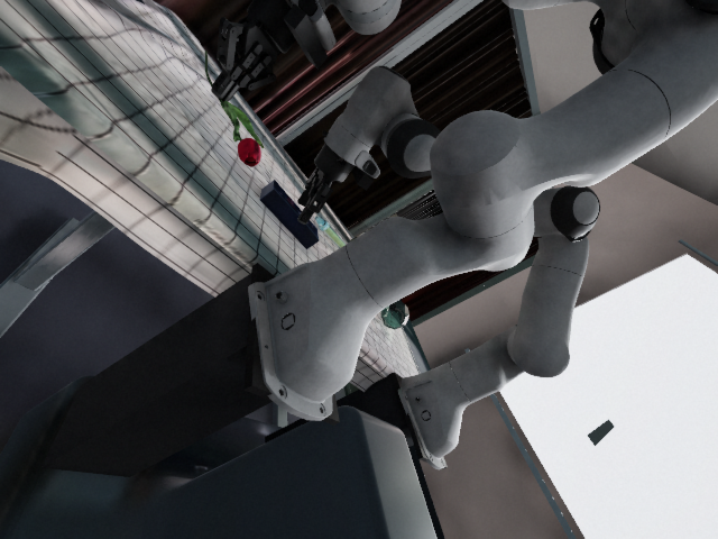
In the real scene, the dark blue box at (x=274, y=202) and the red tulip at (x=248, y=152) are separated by 203 mm, point to point.
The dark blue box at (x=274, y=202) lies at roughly 639 mm from the camera.
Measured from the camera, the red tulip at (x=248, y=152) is 439 mm away.
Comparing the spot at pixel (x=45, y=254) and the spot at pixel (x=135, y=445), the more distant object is the spot at pixel (x=45, y=254).
